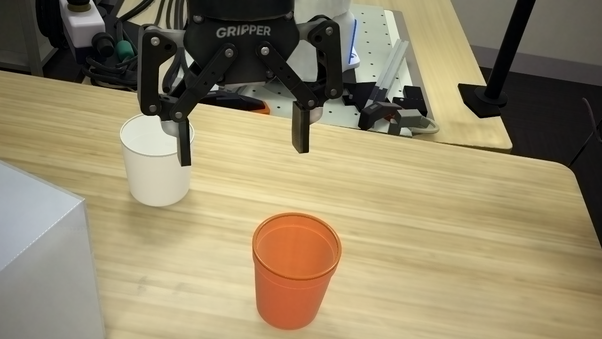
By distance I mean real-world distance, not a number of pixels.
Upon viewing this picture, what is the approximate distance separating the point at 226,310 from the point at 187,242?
0.09 m

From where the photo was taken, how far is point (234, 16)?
39.2 cm

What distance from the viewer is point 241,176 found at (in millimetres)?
696

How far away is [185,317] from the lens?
0.54m

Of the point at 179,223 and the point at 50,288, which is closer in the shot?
the point at 50,288

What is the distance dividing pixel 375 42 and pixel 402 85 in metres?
0.15

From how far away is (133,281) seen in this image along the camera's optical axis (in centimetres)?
56.5

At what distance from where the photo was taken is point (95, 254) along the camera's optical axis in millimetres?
584

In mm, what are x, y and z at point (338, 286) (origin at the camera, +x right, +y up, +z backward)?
(36, -113, -589)

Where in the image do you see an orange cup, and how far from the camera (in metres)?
(286, 278), 0.483 metres

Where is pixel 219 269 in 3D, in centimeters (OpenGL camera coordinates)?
(-7.8, -9.7, -58.8)

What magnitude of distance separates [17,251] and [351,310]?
0.31 meters

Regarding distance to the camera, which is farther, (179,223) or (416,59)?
(416,59)

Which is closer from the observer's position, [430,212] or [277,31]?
[277,31]

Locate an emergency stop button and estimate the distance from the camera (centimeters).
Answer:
(81, 14), 95.8 centimeters

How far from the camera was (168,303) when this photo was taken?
551 mm

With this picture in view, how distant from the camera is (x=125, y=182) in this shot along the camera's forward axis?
0.67 metres

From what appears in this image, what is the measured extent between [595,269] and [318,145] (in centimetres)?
34.0

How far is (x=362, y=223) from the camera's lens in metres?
0.66
